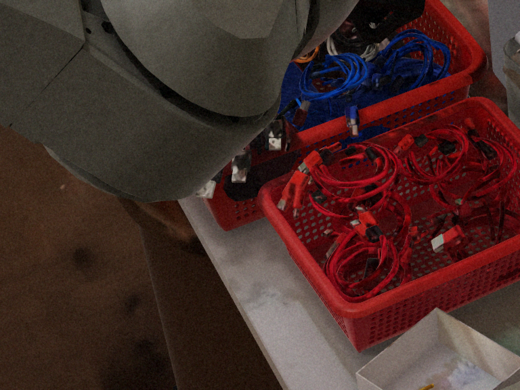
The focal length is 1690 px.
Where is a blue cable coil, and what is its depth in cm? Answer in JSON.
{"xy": [347, 87], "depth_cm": 135.6}
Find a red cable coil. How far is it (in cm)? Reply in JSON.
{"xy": [372, 284], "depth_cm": 126.0}
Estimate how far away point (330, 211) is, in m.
1.37
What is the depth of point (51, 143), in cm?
75.5
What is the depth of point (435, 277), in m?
1.25
